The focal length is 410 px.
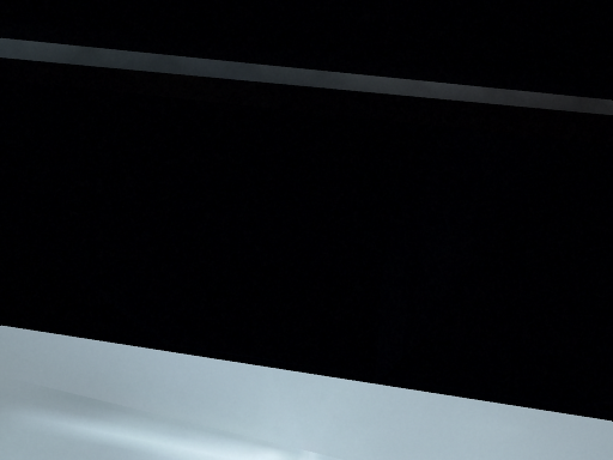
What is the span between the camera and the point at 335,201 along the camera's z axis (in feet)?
2.064

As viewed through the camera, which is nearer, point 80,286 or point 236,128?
point 236,128

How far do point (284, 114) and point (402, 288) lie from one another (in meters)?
0.347

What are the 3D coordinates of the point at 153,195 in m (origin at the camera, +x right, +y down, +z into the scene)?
(-0.264, -0.059, 0.708)

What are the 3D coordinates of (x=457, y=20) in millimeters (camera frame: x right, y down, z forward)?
(58, -80, 157)

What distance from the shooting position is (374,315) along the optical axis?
90.2 cm

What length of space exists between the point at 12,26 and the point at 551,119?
0.269 m

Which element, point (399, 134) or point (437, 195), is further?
point (437, 195)

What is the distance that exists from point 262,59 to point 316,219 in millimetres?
515

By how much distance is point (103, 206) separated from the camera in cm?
56.3

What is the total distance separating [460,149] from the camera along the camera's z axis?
0.424 m

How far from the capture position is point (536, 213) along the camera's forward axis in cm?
26.6

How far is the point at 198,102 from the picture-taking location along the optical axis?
1.529 ft

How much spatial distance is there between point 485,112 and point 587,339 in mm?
456

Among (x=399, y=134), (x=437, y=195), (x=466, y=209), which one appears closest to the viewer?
(x=466, y=209)

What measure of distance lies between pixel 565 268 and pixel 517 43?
20.21 inches

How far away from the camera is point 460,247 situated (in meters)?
0.380

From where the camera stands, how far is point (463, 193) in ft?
1.283

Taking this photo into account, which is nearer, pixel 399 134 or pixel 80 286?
pixel 399 134

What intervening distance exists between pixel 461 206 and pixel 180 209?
598 millimetres

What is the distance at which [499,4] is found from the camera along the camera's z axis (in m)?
0.149

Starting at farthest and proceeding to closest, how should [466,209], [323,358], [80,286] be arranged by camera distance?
[80,286]
[323,358]
[466,209]

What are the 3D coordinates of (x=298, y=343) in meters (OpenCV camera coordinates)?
(-0.017, 0.242, 0.875)
